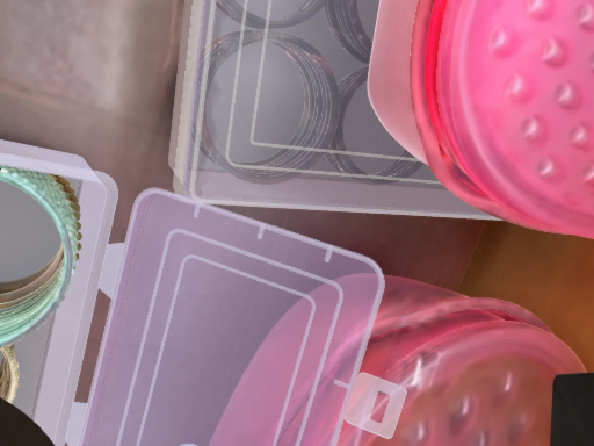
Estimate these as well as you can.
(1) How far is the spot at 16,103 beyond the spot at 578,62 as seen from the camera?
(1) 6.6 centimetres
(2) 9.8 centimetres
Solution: (1) 6.6 centimetres
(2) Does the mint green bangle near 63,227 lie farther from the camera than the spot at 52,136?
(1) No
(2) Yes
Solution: (1) No
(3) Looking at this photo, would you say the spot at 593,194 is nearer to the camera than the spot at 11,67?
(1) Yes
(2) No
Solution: (1) Yes
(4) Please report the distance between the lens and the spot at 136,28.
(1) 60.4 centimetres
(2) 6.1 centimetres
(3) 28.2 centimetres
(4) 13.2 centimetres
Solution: (3) 28.2 centimetres
